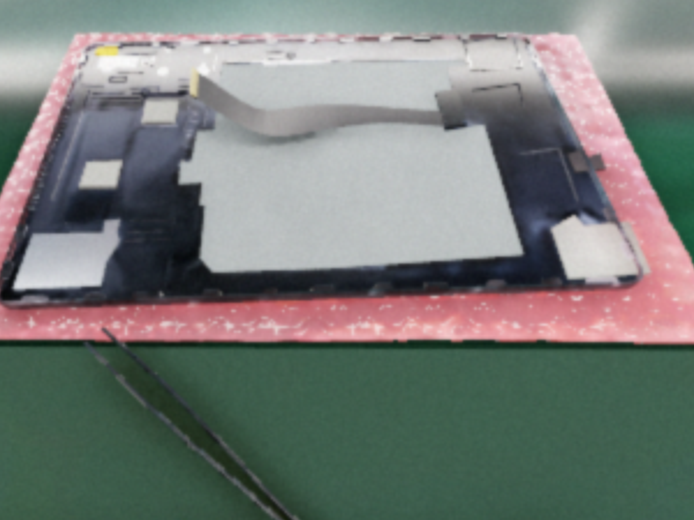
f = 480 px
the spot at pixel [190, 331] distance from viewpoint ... 0.17 meters
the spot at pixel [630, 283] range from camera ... 0.19 meters
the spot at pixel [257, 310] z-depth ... 0.18 meters
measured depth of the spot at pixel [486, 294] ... 0.19 meters
